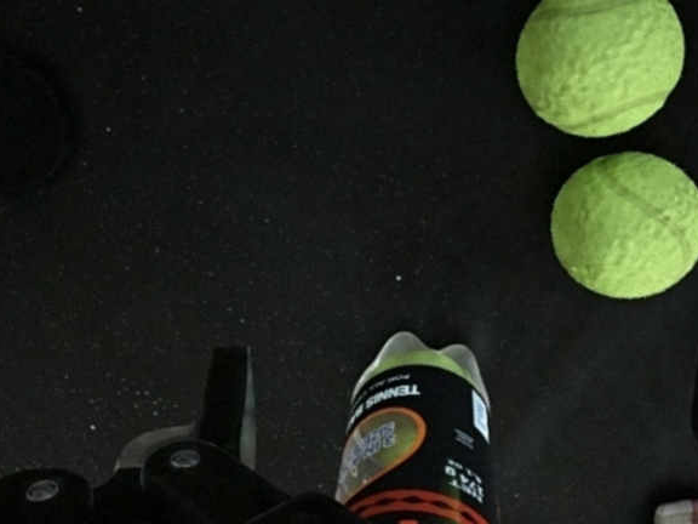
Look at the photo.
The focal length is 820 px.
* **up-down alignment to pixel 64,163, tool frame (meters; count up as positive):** -0.021
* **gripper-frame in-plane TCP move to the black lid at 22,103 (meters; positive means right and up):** [-0.180, +0.014]
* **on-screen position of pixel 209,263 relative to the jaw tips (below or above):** above
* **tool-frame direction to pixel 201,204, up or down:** down
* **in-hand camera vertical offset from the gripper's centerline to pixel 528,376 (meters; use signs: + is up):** -0.139
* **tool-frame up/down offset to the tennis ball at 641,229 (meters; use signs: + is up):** -0.026
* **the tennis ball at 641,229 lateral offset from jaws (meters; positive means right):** +0.114
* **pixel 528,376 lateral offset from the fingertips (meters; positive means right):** +0.097
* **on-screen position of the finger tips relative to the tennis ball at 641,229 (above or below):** below
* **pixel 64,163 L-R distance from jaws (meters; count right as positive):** -0.164
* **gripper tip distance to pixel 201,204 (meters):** 0.302
